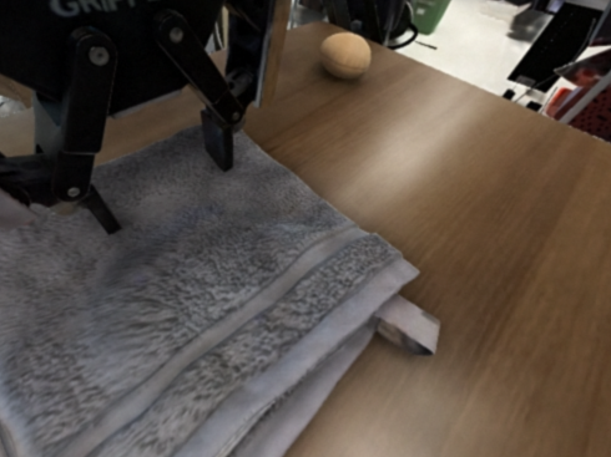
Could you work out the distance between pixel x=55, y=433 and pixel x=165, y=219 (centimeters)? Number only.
9.2
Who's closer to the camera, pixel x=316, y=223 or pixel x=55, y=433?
pixel x=55, y=433
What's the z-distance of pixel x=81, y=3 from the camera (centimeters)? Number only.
6.3
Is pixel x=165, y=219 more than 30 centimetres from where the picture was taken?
nope
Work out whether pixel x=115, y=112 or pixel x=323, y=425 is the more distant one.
pixel x=323, y=425
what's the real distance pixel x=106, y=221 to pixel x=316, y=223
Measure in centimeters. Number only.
10.9
